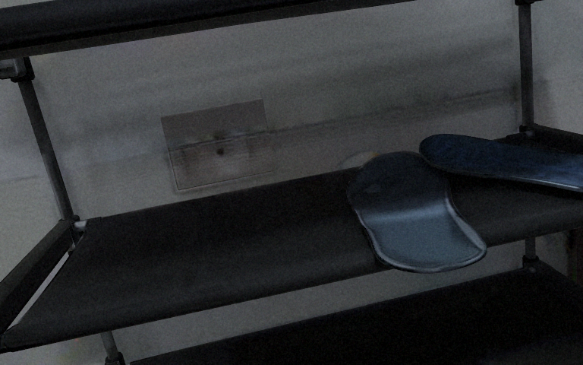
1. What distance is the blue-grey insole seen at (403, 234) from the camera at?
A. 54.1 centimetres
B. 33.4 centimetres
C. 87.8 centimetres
B. 33.4 centimetres
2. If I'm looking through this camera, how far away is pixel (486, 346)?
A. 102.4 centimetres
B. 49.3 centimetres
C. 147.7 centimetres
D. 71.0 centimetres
B. 49.3 centimetres
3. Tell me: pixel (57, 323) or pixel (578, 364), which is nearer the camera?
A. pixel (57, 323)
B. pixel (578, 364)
A. pixel (57, 323)
